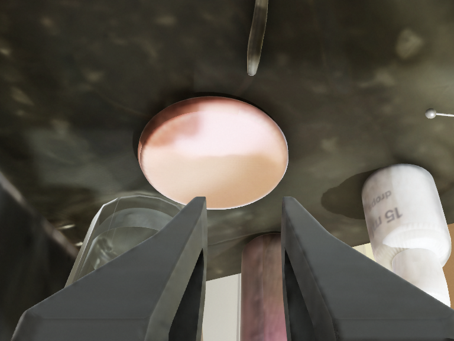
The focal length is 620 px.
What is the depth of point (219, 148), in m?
0.230
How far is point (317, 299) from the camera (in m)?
0.101
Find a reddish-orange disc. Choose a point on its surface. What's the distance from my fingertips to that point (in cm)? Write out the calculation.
Where the fingertips would meet: pixel (244, 216), depth ≈ 16.4 cm
Reddish-orange disc: pixel (238, 155), depth ≈ 23.2 cm
Ahead = object depth - fingertip depth = 23.2 - 16.4 = 6.8 cm
Right of the fingertips ≈ -0.3 cm
Down from the fingertips ≈ -1.8 cm
Straight-line distance = √(ahead² + right² + down²) = √(6.8² + (-0.3)² + (-1.8)²) = 7.0 cm
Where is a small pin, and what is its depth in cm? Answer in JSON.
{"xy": [431, 112], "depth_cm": 22.8}
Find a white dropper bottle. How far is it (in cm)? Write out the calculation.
Pixel: (416, 211)
Edge pixels: (367, 226), (443, 210)
Size in the image = √((443 - 367)² + (226 - 210)²) = 78 px
True size ≈ 3.0 cm
Distance = focal length × true size / size in the image = 620 × 3.0 / 78 = 23.8 cm
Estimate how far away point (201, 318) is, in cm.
15.0
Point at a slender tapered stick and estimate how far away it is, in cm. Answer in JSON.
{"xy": [258, 24], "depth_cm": 20.2}
